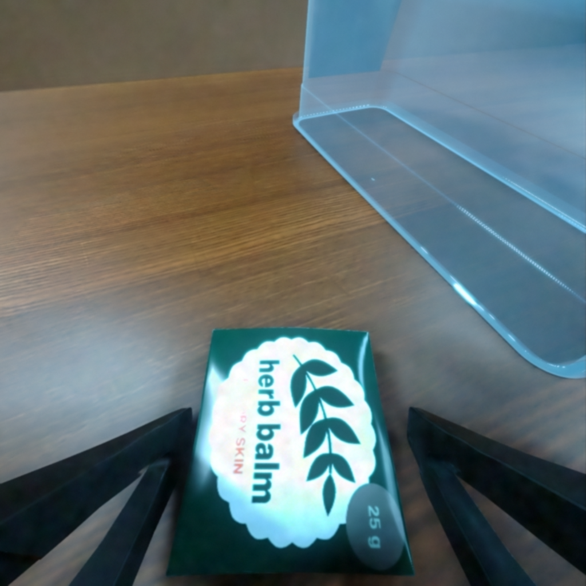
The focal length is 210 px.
am i right that the small dark green box located at <321, 486> is further from camera than point <519, 370>
Yes or no? no
distance camera point <230, 262>
Report lengths in centimeters. Reply in plain English. Its depth is about 13.2 cm.
How far apart, point to point, are point <14, 79> and the small dark green box located at <321, 486>? Report lengths in centimeters. Reply in plain English. Somewhere around 53.9 cm.
Along the viewing direction, how far away is point <452, 524>? Report lengths in centimeters. Reply in plain English. Depth: 5.6 cm.
